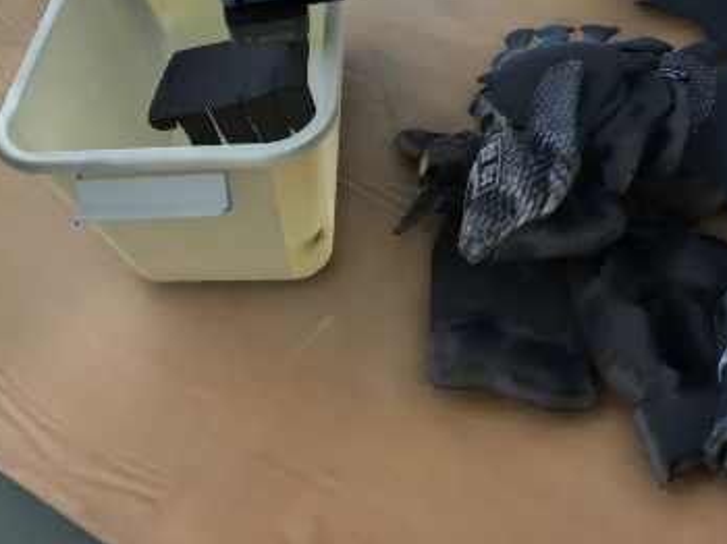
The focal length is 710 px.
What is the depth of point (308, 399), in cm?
42.1
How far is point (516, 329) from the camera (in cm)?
39.9
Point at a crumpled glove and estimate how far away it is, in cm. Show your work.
Location: (507, 158)
Endpoints: (476, 158), (581, 165)
Span in pixels = √((581 − 476)² + (165 − 158)²) = 105 px
True span ≈ 5.8 cm
Depth = focal length × true span ÷ span in pixels = 710 × 5.8 ÷ 105 = 39.2 cm
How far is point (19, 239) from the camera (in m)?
0.536
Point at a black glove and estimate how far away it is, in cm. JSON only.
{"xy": [636, 345], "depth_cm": 37.2}
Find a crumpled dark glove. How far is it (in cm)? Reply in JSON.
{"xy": [647, 104], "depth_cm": 42.3}
